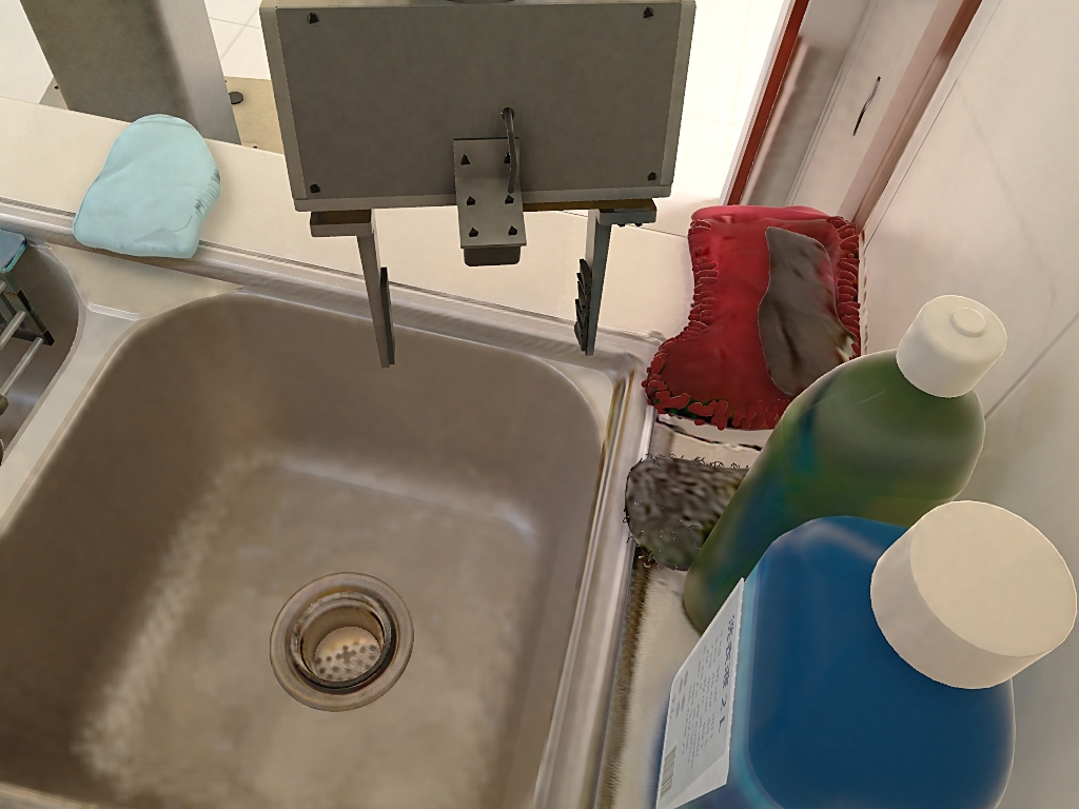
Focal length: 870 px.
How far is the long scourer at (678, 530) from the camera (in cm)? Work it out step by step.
Real size ~ 7.1 cm
Opposite edges: (672, 569), (690, 460)
Apparent size = sqrt((690 - 672)**2 + (569 - 460)**2) = 110 px
Depth = focal length * real size / apparent size = 870 * 7.1 / 110 = 56.2 cm
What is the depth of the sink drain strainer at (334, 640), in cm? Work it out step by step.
Real size ~ 7.7 cm
Opposite edges: (290, 640), (391, 640)
Apparent size = 391 - 290 = 101 px
Depth = focal length * real size / apparent size = 870 * 7.7 / 101 = 66.3 cm
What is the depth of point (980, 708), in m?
0.253
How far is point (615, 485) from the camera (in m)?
0.552
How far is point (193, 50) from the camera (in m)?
1.042
